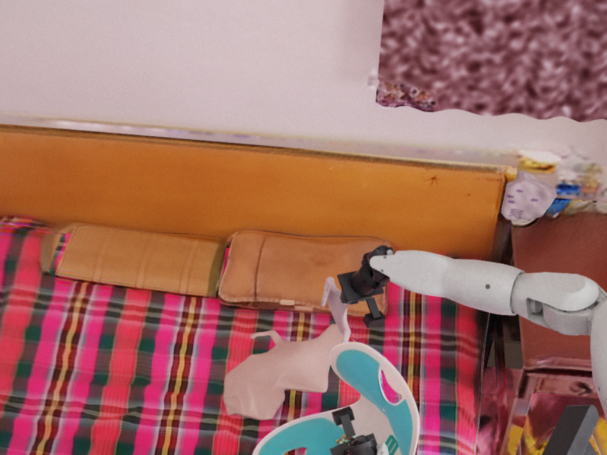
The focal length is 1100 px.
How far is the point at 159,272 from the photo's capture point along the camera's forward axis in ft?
9.593

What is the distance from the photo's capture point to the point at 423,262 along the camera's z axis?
236.1cm

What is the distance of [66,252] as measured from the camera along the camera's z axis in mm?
2961

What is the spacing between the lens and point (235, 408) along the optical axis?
266.2 cm

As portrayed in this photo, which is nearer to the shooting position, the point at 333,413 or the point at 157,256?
the point at 333,413

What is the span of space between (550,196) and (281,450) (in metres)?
0.925

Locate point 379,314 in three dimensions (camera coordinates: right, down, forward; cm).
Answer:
(17.3, 20.0, 252.1)

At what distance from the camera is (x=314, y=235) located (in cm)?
297.8

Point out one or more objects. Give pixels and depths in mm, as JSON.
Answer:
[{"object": "tan rectangular cushion", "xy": [146, 267], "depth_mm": 2932}, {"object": "pale pinkish-grey cloth", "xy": [249, 398], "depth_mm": 2668}]

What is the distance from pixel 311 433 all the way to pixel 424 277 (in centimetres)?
51.8

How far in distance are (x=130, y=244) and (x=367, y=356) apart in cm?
85.3

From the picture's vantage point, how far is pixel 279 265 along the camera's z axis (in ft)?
9.484

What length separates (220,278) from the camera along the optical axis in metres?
2.935

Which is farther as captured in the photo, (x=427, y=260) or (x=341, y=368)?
(x=341, y=368)

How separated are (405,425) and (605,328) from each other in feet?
1.589

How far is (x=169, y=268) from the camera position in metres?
2.931

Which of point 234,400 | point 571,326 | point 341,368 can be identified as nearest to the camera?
point 571,326

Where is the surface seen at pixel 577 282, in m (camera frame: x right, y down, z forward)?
(0.545, 0.109, 2.202)
